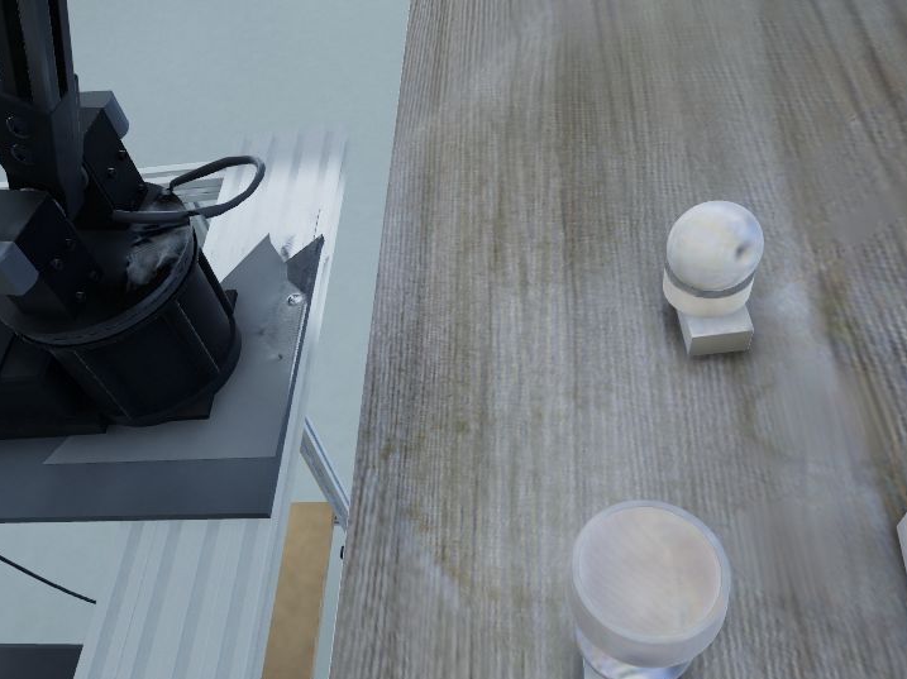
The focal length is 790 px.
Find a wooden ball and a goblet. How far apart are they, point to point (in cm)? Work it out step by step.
Wooden ball: at (705, 234), depth ~ 35.2 cm
Goblet: at (649, 574), depth ~ 26.3 cm
Offset across the image ~ 14.3 cm
Depth offset = 35.2 - 26.3 = 8.9 cm
Total distance = sqrt(offset across the image**2 + depth offset**2) = sqrt(14.3**2 + 8.9**2) = 16.8 cm
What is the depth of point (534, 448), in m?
0.375
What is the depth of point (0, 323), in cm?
39.7
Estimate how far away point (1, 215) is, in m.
0.313
